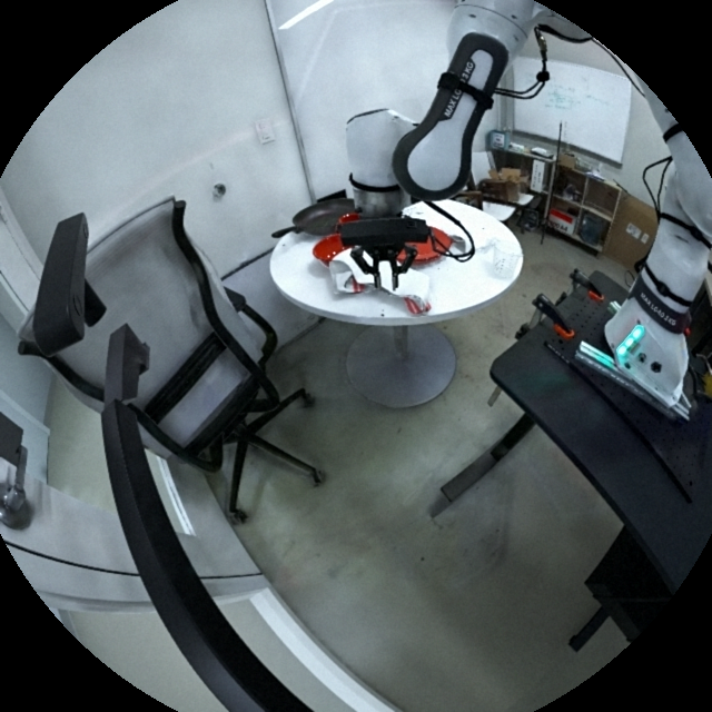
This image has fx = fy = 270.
Tell me the distance from the camera to the black frying pan at (x=323, y=213).
=> 1112 millimeters
which of the spot at pixel (x=357, y=367) and the clear measuring cup at (x=506, y=248) does the camera see from farther away
=> the spot at pixel (x=357, y=367)
Please determine how far apart the clear measuring cup at (x=506, y=248) and the black frying pan at (x=323, y=213) are.
=> 803 millimeters
Determine whether the spot at pixel (x=554, y=297) is positioned at a distance of less than 900 millimeters from the camera. Return a boolean.
=> false
Who's closer to the camera, the spot at pixel (x=443, y=569) or the spot at pixel (x=553, y=398)?
=> the spot at pixel (x=553, y=398)
Can you tell how far the spot at pixel (x=148, y=170) is from the camera?
=> 692 millimeters
Give me the depth of the spot at pixel (x=206, y=171).
=> 867 millimeters
